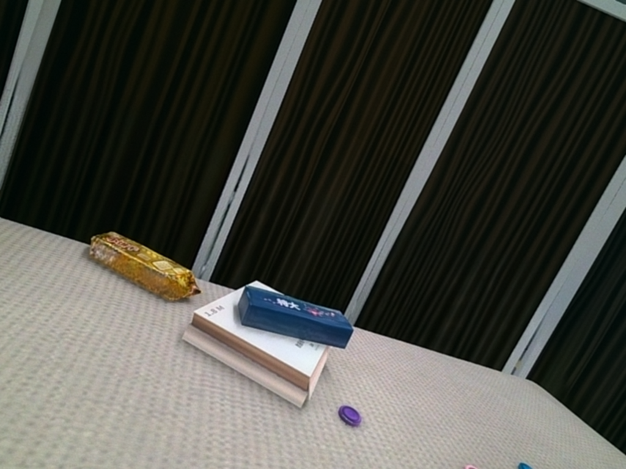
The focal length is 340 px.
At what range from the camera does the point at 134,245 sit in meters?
0.55

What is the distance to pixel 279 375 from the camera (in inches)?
16.22

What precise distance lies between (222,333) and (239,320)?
0.04 m

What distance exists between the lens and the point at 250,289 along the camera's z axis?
48.7 cm

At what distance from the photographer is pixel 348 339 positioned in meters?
0.51

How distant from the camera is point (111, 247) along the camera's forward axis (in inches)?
20.56

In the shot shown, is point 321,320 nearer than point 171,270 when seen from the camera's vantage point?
Yes

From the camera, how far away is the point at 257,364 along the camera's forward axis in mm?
416

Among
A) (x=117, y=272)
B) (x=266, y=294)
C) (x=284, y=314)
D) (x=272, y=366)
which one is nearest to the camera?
(x=272, y=366)

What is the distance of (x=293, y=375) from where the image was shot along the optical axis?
16.04 inches

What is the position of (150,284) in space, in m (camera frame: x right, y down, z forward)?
(-0.242, 0.074, 0.511)

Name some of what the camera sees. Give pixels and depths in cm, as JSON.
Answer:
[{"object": "golden snack package", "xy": [182, 283], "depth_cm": 51.9}, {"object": "flat rectangular block", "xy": [258, 348], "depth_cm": 41.4}, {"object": "dark blue long box", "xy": [290, 310], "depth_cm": 47.5}]

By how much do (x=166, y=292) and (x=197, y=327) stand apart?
104 millimetres

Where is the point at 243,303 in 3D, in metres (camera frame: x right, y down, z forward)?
(-0.094, 0.094, 0.468)

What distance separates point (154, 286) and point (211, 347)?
0.15 meters

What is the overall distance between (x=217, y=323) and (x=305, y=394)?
13.6 centimetres

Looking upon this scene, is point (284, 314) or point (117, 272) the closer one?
point (284, 314)

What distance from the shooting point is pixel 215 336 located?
430 millimetres
